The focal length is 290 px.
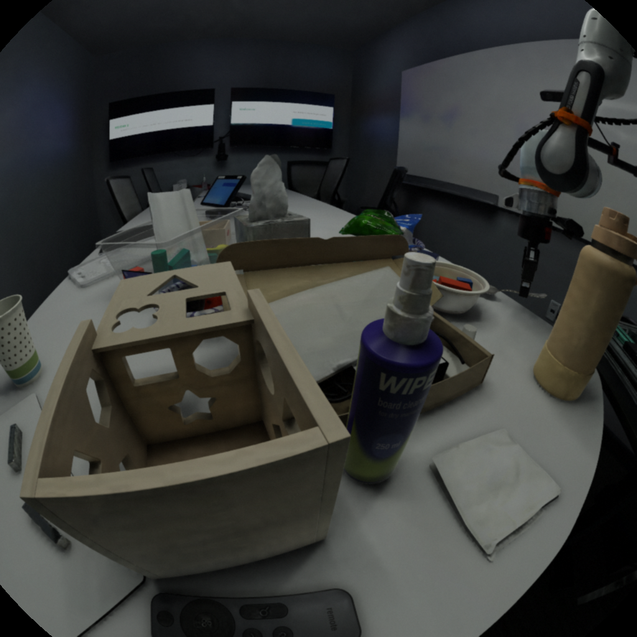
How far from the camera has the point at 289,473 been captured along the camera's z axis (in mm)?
98

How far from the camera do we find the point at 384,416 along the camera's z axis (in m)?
0.17

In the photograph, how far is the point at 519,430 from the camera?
0.26m

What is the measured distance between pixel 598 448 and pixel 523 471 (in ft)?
0.49

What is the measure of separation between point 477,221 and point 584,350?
1.86 m

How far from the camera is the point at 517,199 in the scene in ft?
1.47

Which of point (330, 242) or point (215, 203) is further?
point (215, 203)

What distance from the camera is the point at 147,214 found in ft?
4.69

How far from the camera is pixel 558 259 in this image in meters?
1.20

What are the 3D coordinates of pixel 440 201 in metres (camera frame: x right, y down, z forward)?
(1.003, -0.967, 2.079)

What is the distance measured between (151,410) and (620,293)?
51.1 centimetres

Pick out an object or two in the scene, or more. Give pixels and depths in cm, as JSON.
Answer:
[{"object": "chair", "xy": [120, 203], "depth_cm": 133.6}, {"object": "white folded napkin", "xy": [496, 504], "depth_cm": 18.0}, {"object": "tan water bottle", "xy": [575, 328], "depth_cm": 25.9}, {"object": "wooden shape sorter box", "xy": [267, 416], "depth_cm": 23.0}]

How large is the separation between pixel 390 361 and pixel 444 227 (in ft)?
7.60

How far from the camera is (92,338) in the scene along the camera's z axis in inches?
6.21

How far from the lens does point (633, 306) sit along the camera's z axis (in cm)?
78.3

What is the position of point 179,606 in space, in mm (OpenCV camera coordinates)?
(-94, 194, 105)

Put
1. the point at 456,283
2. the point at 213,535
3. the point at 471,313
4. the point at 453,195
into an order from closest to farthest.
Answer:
1. the point at 213,535
2. the point at 456,283
3. the point at 471,313
4. the point at 453,195

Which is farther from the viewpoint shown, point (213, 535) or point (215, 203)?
point (215, 203)
